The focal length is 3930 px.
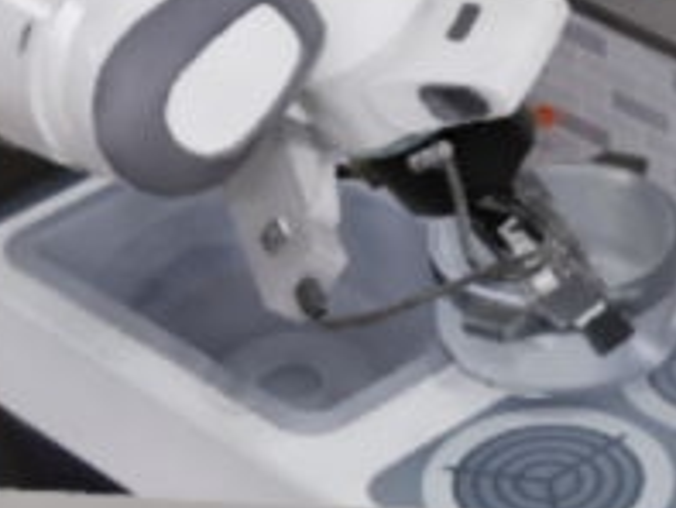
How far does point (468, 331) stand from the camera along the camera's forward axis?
1.82 meters

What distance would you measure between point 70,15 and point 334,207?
0.15 meters

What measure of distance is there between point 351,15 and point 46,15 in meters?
0.13

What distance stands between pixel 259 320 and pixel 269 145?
0.34 m

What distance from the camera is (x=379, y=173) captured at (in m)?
1.74

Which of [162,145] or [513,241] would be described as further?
[513,241]

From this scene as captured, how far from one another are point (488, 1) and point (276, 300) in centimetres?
15.8

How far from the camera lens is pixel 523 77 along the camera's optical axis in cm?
166.4

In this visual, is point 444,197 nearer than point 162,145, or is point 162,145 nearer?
point 162,145

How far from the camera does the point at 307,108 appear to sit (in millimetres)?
1711

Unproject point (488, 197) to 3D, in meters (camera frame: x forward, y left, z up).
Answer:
(1.730, -0.067, 0.025)

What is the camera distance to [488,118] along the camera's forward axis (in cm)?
167.5

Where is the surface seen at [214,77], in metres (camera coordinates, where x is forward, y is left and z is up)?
(1.620, 0.051, 0.073)

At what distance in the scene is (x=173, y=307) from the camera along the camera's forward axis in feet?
6.90

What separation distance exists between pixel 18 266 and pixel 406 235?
20.2 cm

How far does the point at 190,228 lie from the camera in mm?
2103

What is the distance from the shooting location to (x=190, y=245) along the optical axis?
2107 mm

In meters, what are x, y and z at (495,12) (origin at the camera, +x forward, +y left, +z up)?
(1.680, -0.068, 0.104)

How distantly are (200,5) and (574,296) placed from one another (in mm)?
246

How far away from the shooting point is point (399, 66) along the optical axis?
5.511 feet
